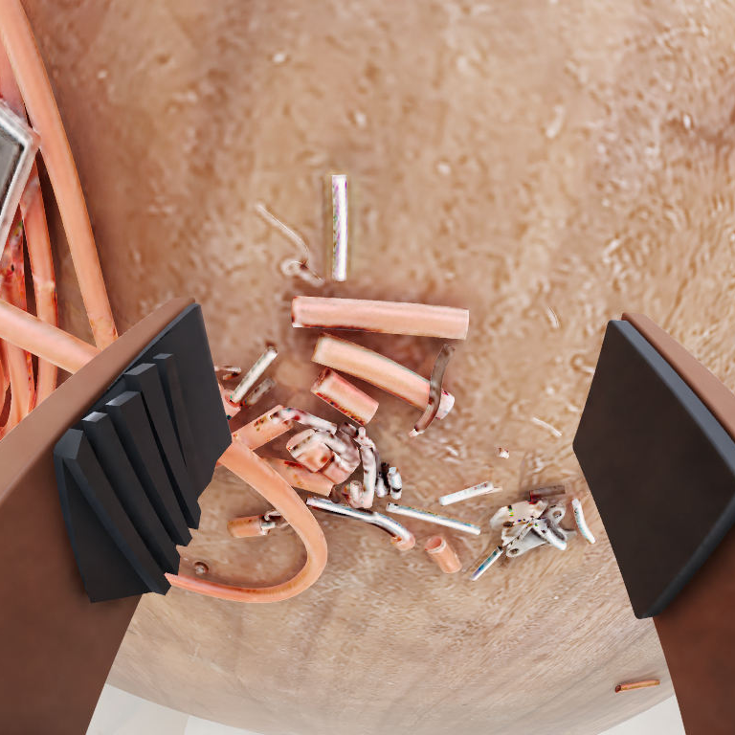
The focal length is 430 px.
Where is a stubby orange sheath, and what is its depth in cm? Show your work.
Position in the image: (345, 394)
Edges: (317, 378), (372, 416)
Size in pixels = sqrt((372 - 317)^2 + (416 - 378)^2) = 67 px
Actual size ≈ 1.9 cm
Distance from the camera = focal length * actual size / size in pixels = 430 * 1.9 / 67 = 12.2 cm
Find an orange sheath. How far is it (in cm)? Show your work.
Position in the image: (437, 322)
Edges: (290, 310), (467, 323)
Size in pixels = sqrt((467 - 290)^2 + (323 - 310)^2) = 177 px
Actual size ≈ 4.3 cm
Distance from the camera = focal length * actual size / size in pixels = 430 * 4.3 / 177 = 10.4 cm
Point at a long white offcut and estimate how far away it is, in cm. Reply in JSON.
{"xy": [456, 525], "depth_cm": 14.5}
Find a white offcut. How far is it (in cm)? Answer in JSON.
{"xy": [343, 185], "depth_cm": 9.0}
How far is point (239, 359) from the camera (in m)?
0.119
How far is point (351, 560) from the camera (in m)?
0.166
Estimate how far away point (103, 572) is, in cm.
3.6
